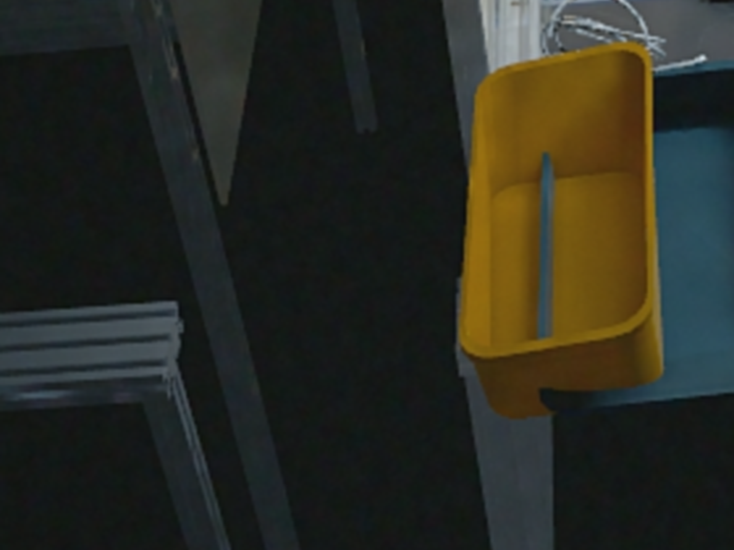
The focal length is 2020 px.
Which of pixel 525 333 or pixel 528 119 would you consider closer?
pixel 525 333

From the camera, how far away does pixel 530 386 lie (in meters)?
1.498

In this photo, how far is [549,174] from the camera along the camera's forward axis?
1666 mm

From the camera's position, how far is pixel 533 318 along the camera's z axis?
1578 mm

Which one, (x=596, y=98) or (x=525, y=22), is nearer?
(x=596, y=98)

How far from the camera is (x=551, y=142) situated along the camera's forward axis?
168.0cm

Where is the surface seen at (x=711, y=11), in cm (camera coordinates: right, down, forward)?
(32.7, -25.0, 191.3)

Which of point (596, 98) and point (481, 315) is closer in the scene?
point (481, 315)

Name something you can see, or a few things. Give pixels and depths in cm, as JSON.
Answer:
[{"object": "yellow storage bin", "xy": [598, 192], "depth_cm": 166.5}]

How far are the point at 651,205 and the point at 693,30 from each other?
418 mm

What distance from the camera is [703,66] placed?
5.690 feet

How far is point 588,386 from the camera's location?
58.71 inches

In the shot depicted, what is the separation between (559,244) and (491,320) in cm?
9.5

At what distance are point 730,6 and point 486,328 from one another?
0.530 m

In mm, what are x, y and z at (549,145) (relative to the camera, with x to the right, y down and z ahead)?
(152, -108, 1681)

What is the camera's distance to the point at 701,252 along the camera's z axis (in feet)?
5.419

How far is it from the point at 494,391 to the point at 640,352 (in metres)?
0.115

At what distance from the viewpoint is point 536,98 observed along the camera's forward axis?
1678mm
